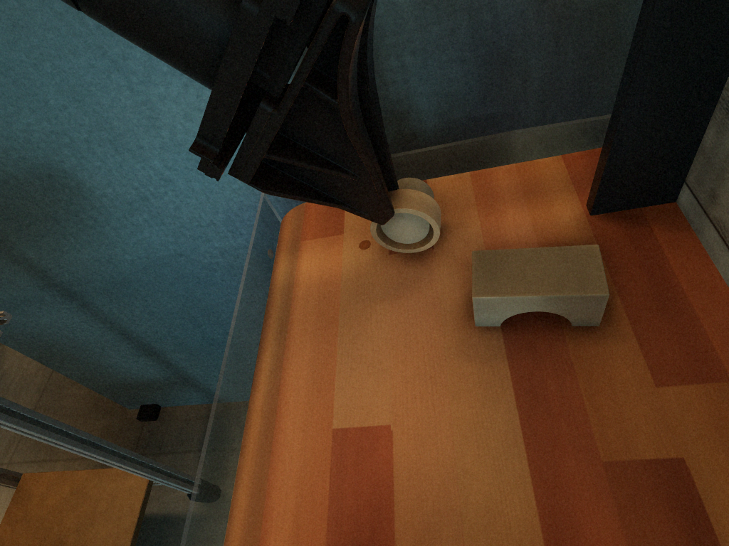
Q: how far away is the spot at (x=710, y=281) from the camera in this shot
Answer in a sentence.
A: The camera is separated from the spot at (x=710, y=281) by 8.5 inches.
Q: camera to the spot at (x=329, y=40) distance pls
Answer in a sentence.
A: From the look of it, the spot at (x=329, y=40) is 6.3 inches from the camera.
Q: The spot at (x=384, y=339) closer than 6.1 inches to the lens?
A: no
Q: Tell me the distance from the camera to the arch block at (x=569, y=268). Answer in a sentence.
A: The z-distance from the camera to the arch block at (x=569, y=268) is 8.1 inches.
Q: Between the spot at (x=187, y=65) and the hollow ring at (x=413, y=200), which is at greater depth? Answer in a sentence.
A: Comparing the hollow ring at (x=413, y=200) and the spot at (x=187, y=65), the more distant object is the hollow ring at (x=413, y=200).
